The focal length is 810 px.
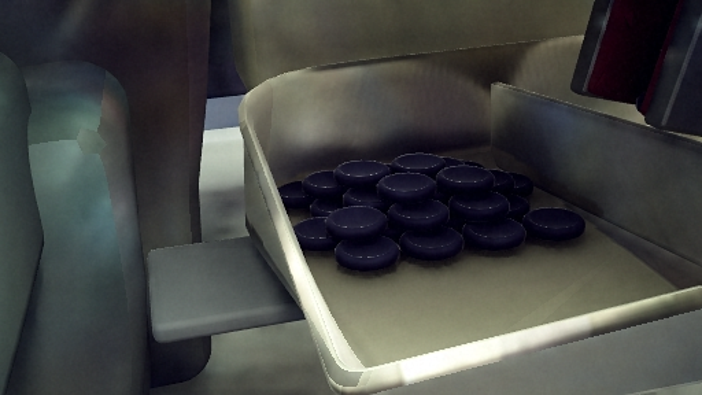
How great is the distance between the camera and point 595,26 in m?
0.16

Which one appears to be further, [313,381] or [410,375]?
[313,381]

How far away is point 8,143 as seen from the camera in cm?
15.0

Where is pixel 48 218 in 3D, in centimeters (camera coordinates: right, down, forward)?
(-6.4, 0.4, 17.1)

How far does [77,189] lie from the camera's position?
171mm

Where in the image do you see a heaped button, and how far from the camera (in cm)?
(391, 191), 19.6 cm

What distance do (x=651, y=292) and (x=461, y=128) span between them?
0.09 metres

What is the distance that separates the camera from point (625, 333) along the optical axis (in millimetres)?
116

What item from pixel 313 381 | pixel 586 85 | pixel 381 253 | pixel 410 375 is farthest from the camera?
pixel 313 381

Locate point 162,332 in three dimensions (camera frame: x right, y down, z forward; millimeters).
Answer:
(-39, 28, 169)

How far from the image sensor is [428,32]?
23.8 centimetres

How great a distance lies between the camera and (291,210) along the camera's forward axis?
0.22m

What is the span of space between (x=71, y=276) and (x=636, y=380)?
11.7 centimetres

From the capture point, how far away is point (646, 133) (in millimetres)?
176

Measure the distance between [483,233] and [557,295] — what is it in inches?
1.06

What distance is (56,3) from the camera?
0.715 feet

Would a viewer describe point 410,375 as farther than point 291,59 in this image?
No

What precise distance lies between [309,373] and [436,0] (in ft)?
0.46
